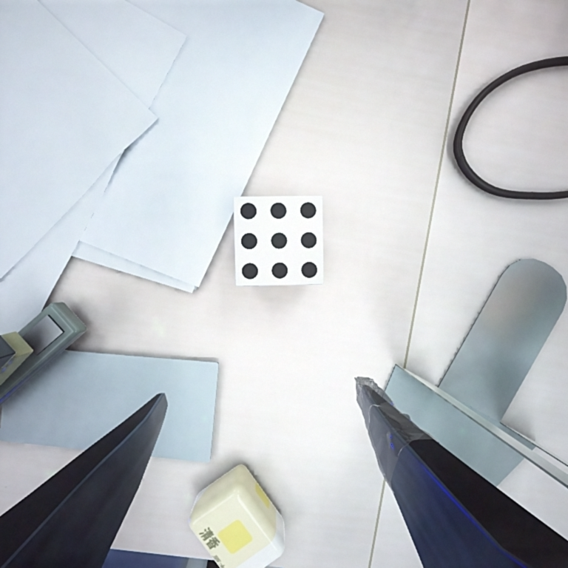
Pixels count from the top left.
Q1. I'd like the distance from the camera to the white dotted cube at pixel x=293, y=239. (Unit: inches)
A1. 5.5 inches.

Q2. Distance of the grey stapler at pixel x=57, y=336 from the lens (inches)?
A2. 6.7 inches.

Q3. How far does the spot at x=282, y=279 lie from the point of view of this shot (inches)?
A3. 5.5 inches.

